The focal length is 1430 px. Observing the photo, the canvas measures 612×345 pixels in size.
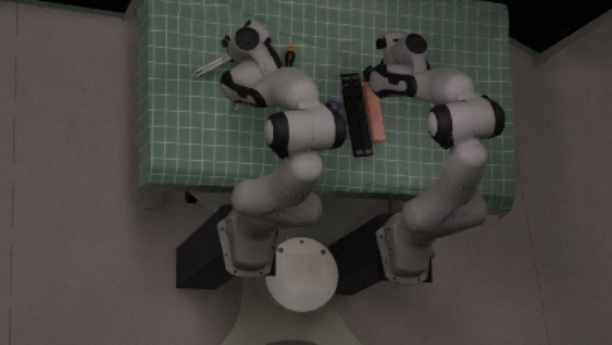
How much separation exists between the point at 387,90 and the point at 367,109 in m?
0.327

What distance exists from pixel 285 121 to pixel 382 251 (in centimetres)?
86.1

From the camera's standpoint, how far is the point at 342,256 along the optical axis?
188.90 inches

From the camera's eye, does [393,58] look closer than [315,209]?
No

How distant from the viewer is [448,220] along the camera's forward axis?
4069 millimetres

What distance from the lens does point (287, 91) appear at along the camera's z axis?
3.732 m

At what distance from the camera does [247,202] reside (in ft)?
12.844

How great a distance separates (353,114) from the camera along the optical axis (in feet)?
14.671

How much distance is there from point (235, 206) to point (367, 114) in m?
0.734

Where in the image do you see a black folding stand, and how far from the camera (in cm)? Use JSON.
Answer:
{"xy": [361, 144], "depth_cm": 445.8}

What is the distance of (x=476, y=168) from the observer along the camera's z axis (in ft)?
12.761

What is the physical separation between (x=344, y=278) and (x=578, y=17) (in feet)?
4.253

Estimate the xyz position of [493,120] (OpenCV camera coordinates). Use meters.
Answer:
(0.510, -0.142, 3.898)

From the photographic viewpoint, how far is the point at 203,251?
4546 mm

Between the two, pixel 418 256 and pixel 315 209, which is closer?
pixel 315 209

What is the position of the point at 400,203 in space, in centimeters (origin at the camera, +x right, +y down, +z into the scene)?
(34.6, 11.4, 522.9)

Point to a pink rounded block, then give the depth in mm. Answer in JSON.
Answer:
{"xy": [379, 129], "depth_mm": 4482}

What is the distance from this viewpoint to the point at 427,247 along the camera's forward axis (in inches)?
170.49

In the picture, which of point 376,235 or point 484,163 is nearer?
point 484,163
